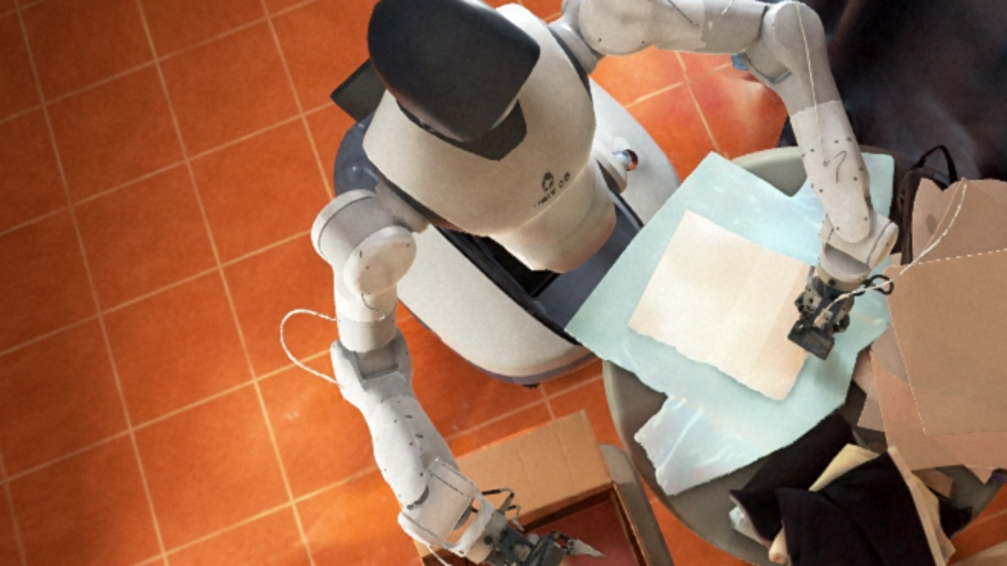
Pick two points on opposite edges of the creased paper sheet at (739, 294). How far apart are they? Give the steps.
Physical span ≈ 21.9 cm
Endpoints: (707, 363), (763, 247)
Span in pixels = √((763 - 707)² + (363 - 247)²) = 129 px
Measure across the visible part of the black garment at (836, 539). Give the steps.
Physical span ≈ 20.1 cm
Endpoints: (785, 542), (926, 535)
Span in pixels = √((926 - 785)² + (542 - 535)²) = 141 px
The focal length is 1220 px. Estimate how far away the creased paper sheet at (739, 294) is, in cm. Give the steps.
Depth = focal length · physical span / span in pixels = 1220 · 21.9 / 129 = 207.1 cm
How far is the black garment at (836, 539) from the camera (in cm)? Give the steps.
Depth = focal length · physical span / span in pixels = 1220 · 20.1 / 141 = 173.9 cm
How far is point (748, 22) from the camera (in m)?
1.826
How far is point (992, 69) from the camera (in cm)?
190.9
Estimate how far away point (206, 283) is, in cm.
287.1
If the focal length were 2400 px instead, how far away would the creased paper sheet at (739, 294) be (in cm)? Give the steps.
Depth = focal length · physical span / span in pixels = 2400 · 21.9 / 129 = 407.4 cm
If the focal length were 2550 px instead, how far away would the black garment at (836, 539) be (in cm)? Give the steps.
Depth = focal length · physical span / span in pixels = 2550 · 20.1 / 141 = 363.5 cm
